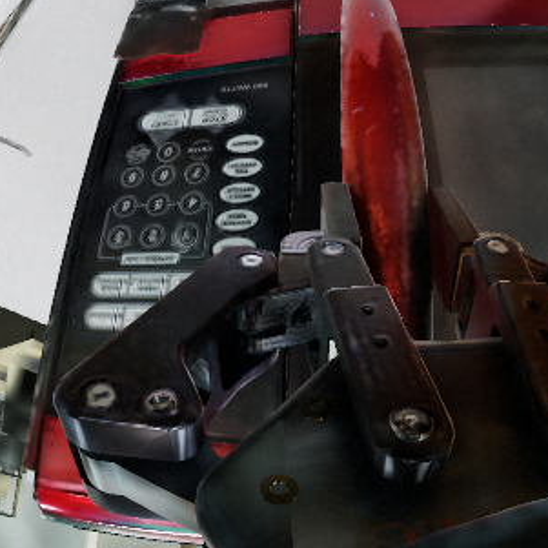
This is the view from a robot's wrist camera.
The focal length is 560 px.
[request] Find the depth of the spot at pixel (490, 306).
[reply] 0.107 m
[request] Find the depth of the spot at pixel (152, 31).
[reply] 0.282 m
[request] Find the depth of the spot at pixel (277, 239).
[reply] 0.221 m
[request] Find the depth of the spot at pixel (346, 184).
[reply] 0.159 m
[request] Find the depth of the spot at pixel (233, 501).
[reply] 0.071 m
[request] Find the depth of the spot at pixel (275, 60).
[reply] 0.261 m
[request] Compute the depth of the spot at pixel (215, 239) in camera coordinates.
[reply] 0.226 m
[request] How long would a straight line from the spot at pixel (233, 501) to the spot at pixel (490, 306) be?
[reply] 0.065 m
